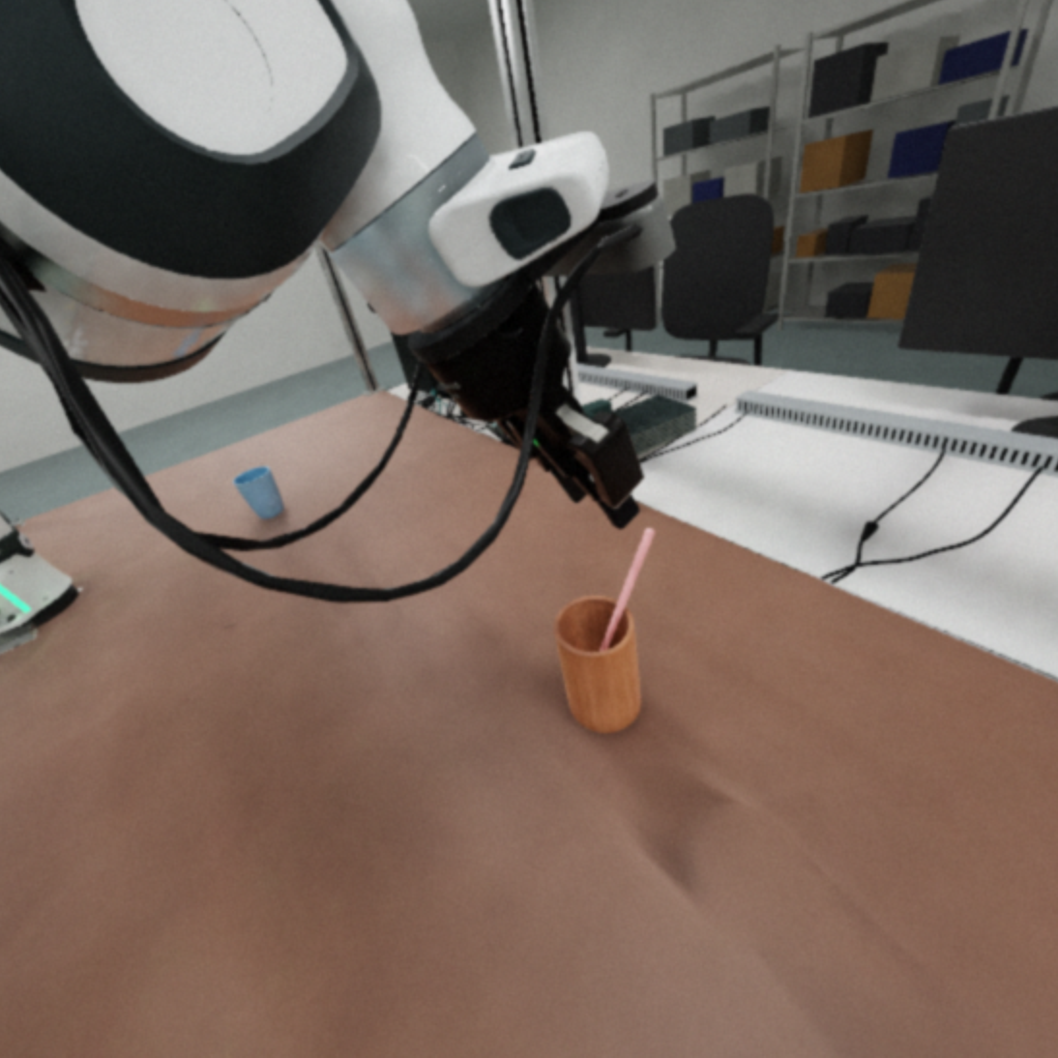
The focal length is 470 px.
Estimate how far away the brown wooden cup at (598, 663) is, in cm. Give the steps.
Real span ≈ 14.6 cm
Endpoints: (590, 596), (607, 732)
Span in the image = √((607 − 590)² + (732 − 596)²) = 137 px
Depth = focal length × real span / span in the image = 470 × 14.6 / 137 = 50.1 cm
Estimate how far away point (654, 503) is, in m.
0.865
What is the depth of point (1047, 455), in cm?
72.0
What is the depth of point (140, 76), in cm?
10.6
